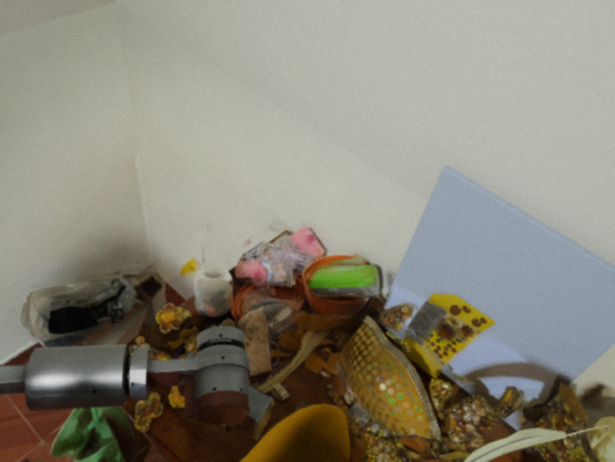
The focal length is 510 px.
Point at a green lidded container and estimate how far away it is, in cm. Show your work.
Location: (339, 278)
Opposite edges: (305, 280), (379, 280)
Span in the image = 379 - 305 = 74 px
True span: about 15.1 cm
Depth = focal length * true span / span in the image = 510 * 15.1 / 74 = 104.1 cm
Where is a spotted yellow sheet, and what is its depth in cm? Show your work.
Location: (446, 326)
Opposite edges: (421, 308), (460, 349)
Span in the image = sqrt((460 - 421)^2 + (349 - 308)^2) = 57 px
True span: about 10.8 cm
Depth = focal length * true span / span in the image = 510 * 10.8 / 57 = 96.6 cm
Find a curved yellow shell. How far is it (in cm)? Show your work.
Location: (367, 351)
Opposite edges: (349, 339), (432, 439)
Span in the image = sqrt((432 - 349)^2 + (439 - 339)^2) = 130 px
True span: about 22.1 cm
Depth = focal length * true span / span in the image = 510 * 22.1 / 130 = 86.7 cm
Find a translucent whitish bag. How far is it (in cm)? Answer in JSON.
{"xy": [91, 295], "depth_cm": 162.6}
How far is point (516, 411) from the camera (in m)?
0.951
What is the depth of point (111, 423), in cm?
144.4
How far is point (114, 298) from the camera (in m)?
1.627
